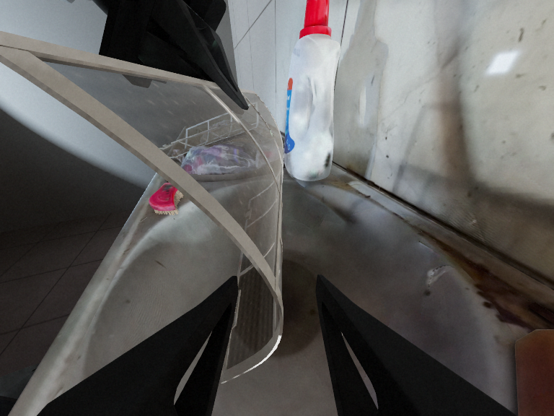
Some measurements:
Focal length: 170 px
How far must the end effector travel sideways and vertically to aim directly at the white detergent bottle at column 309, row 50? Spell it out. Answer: Fifty-seven millimetres right; two hundred fifty-five millimetres up
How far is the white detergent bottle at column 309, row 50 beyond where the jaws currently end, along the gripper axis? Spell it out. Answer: Three hundred twenty-nine millimetres
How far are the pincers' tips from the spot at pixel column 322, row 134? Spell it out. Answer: Three hundred forty-one millimetres
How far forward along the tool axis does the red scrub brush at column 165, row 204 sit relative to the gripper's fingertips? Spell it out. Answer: Two hundred fifteen millimetres
